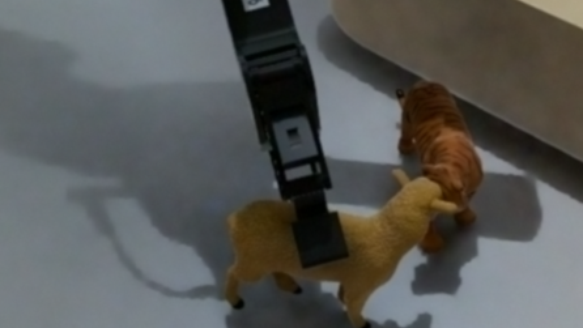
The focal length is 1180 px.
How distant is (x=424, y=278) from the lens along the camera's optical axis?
0.507m

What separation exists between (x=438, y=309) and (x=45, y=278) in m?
0.168

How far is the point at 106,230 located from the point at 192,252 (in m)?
0.043

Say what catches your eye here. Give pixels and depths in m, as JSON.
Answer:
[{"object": "tan animal toy", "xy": [378, 256], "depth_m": 0.446}, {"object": "orange tiger toy", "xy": [456, 173], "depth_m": 0.486}]

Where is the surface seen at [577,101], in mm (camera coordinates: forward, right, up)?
(541, 130, 28)

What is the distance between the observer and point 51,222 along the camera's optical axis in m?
0.536

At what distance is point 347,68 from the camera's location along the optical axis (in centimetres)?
64.7

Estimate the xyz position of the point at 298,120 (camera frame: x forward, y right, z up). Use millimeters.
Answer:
(430, 3, 16)

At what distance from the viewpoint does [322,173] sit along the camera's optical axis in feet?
1.407

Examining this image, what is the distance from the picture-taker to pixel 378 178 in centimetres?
56.6

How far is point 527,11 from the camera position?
539mm

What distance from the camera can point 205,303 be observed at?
493 millimetres

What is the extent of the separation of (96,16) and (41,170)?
0.153 m

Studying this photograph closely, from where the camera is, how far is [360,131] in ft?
1.961
